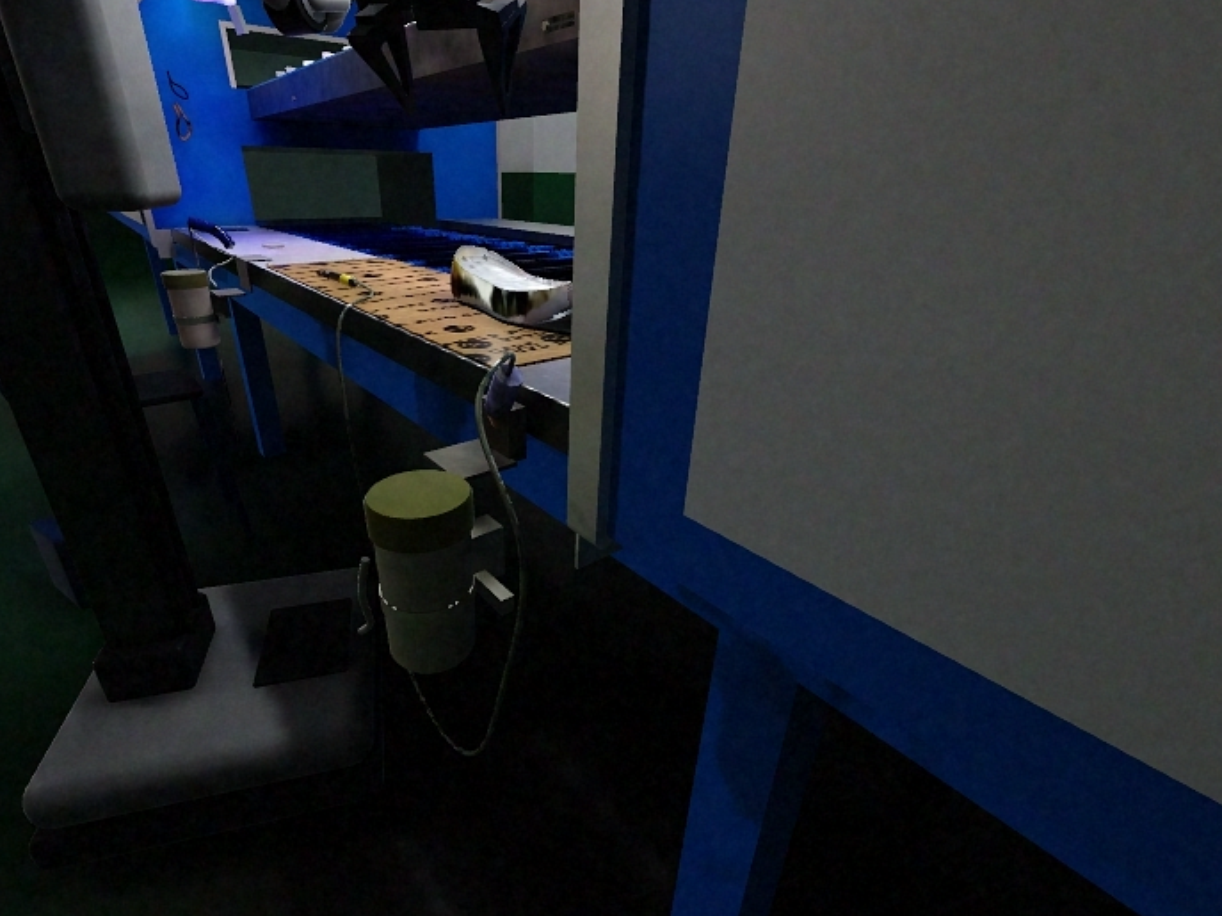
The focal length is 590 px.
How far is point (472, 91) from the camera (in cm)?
119.0
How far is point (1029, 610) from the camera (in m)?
0.182
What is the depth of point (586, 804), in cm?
101.9
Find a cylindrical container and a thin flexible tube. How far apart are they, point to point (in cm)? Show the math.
Cylindrical container: at (447, 550), depth ≈ 40.9 cm
Thin flexible tube: at (497, 479), depth ≈ 34.6 cm
Gap across the image ≈ 6.5 cm
Depth gap = 40.9 - 34.6 = 6.3 cm
Straight-line distance = √(gap across the image² + depth gap²) = √(6.5² + 6.3²) = 9.1 cm
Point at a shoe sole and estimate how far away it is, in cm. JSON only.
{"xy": [497, 274], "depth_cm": 75.5}
